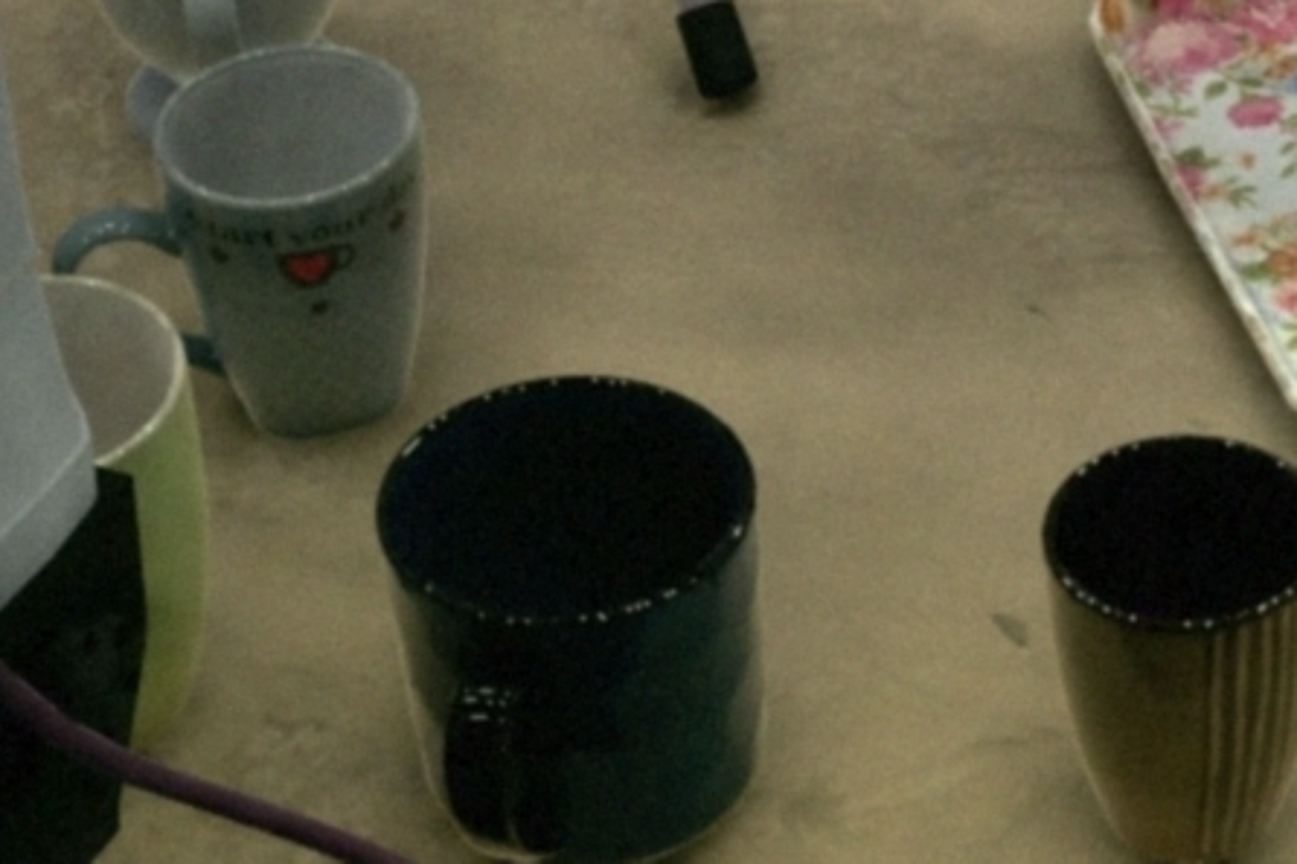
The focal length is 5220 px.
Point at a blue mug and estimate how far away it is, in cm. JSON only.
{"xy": [553, 545], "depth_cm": 128.1}
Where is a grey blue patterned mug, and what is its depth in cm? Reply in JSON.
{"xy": [263, 210], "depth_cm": 131.9}
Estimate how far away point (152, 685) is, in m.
1.267
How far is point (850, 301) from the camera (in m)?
1.415
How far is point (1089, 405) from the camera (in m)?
1.373
